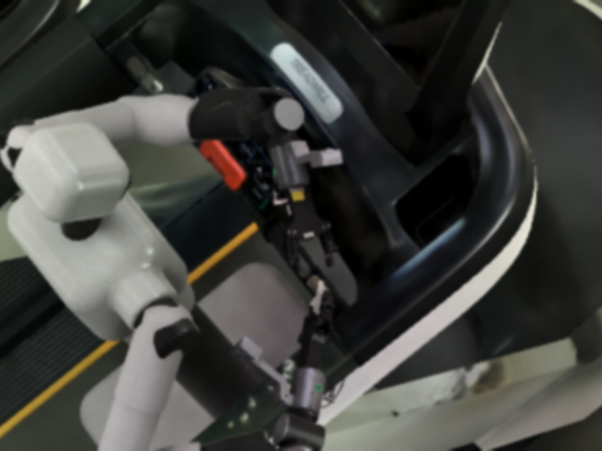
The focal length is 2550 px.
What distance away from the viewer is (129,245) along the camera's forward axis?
429.6 centimetres

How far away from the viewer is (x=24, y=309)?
5775mm

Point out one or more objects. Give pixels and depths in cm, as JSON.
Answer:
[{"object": "red emergency stop key", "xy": [217, 154], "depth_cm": 474.2}]

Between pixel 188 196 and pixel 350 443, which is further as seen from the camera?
pixel 188 196

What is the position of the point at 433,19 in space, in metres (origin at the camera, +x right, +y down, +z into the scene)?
(0.230, -0.359, 4.433)

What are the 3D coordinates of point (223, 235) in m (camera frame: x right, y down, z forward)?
(-0.173, 0.023, 5.676)

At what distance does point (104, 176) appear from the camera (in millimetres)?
4180

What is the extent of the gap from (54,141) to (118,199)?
0.490ft

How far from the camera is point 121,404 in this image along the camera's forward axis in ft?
14.146

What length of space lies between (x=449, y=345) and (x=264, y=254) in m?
0.481

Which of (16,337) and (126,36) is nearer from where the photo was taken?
(126,36)

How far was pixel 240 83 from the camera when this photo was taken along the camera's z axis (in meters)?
4.752

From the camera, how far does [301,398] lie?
4368mm

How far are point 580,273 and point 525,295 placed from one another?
0.416 feet

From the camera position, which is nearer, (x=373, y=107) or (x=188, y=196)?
(x=373, y=107)

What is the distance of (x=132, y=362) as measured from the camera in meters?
4.291

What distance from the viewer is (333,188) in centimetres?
468.7

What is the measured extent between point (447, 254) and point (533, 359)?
0.749 metres
